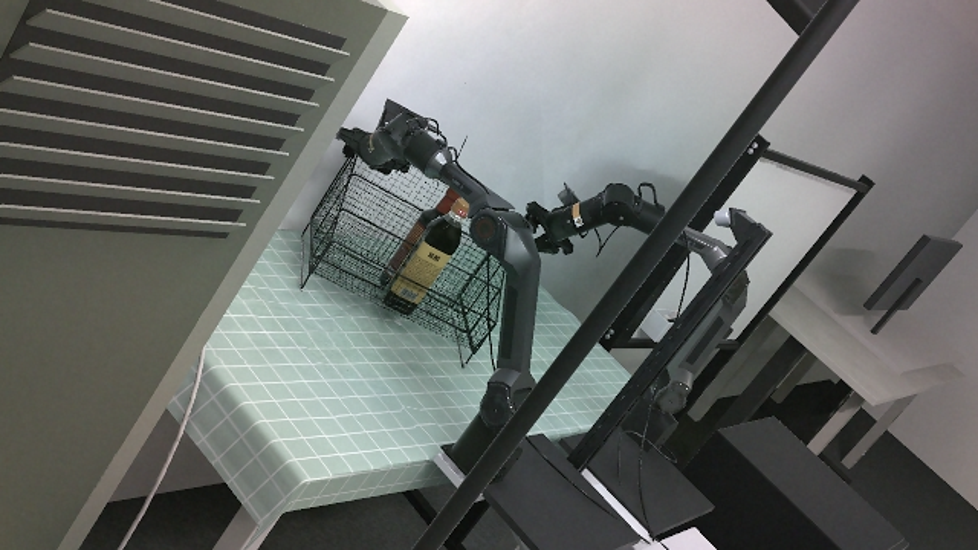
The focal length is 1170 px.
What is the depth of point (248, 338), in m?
1.870
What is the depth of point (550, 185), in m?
2.897
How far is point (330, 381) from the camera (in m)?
1.911
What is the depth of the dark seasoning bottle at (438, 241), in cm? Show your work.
Real size ~ 6.7 cm
Edge pixels: (423, 231), (454, 251)
Apparent size = sqrt((454 - 423)**2 + (251 - 231)**2) = 37 px
Distance = focal length * real size / apparent size = 1170 * 6.7 / 37 = 211.9 cm
